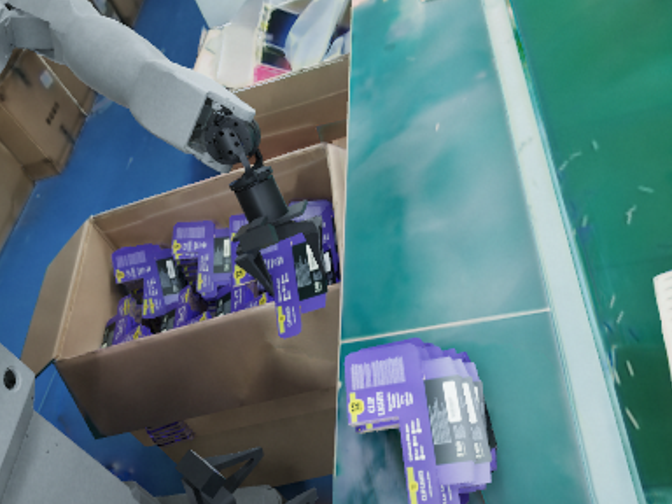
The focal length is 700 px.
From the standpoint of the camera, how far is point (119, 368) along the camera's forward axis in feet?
4.260

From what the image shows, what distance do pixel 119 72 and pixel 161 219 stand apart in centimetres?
68.8

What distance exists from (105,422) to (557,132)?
99.4cm

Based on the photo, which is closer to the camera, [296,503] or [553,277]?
[296,503]

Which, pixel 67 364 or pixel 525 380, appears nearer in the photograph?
pixel 525 380

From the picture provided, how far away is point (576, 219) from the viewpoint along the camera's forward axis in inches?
40.84

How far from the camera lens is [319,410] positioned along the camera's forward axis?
1467 millimetres

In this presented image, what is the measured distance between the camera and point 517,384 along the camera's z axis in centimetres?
88.6

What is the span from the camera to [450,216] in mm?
1112

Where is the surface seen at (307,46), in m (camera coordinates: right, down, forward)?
(-0.098, -0.690, 2.307)

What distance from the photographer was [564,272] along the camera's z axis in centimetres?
97.2

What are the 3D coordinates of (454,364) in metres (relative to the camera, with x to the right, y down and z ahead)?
(0.140, 0.134, 0.843)

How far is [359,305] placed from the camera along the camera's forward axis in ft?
3.452

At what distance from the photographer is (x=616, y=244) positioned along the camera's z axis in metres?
0.987

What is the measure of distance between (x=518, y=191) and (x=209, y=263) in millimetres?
709

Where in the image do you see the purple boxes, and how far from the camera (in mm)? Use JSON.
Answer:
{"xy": [161, 286], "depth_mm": 1532}

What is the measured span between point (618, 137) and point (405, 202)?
34.8 centimetres
